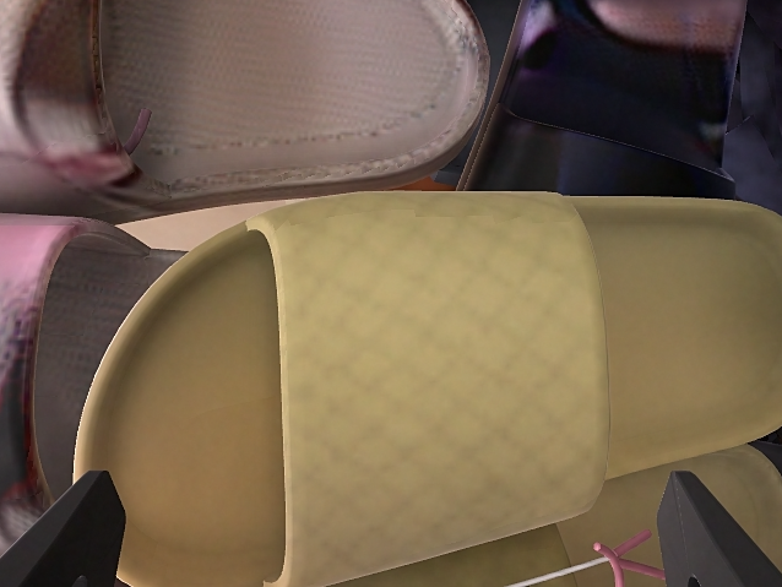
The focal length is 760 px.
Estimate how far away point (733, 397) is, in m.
0.26
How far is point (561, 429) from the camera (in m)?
0.18
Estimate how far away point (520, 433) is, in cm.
18.0
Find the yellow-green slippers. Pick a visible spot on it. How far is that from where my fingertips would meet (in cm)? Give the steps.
Where the fingertips would meet: at (390, 490), depth ≈ 12.4 cm
Yellow-green slippers: at (383, 446), depth ≈ 17.7 cm
Ahead = object depth - fingertip depth = 17.7 - 12.4 = 5.3 cm
Right of the fingertips ≈ -0.4 cm
Down from the fingertips ≈ 0.8 cm
Total distance = √(ahead² + right² + down²) = √(5.3² + (-0.4)² + 0.8²) = 5.4 cm
